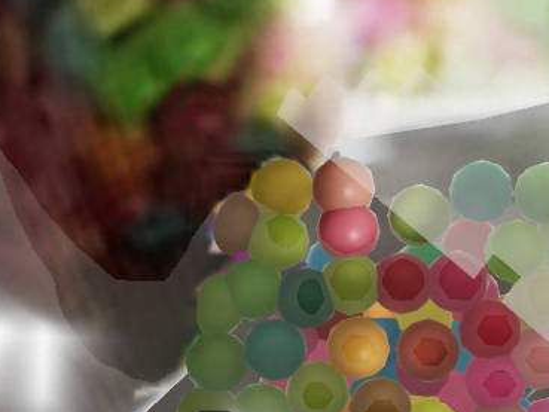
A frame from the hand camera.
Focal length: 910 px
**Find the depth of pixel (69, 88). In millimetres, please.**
101

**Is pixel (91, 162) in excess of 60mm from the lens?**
yes

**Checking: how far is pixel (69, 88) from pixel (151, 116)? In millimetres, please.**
9

